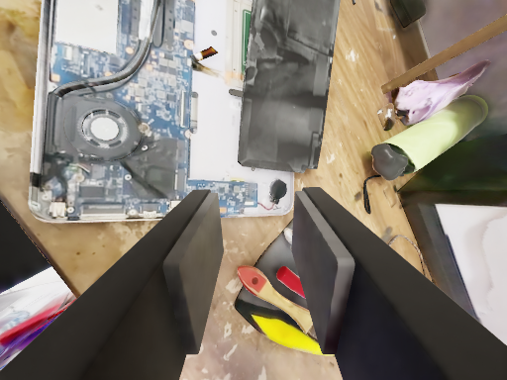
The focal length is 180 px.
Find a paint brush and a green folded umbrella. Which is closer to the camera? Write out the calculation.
Paint brush: at (255, 280), depth: about 19.5 cm
Green folded umbrella: at (386, 154), depth: about 23.0 cm
Comparison: 19.5 < 23.0
Closer to the camera: paint brush
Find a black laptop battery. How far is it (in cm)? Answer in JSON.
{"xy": [278, 134], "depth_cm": 20.3}
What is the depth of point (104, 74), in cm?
15.2
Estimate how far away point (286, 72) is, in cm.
20.7
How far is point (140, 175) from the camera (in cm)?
15.9
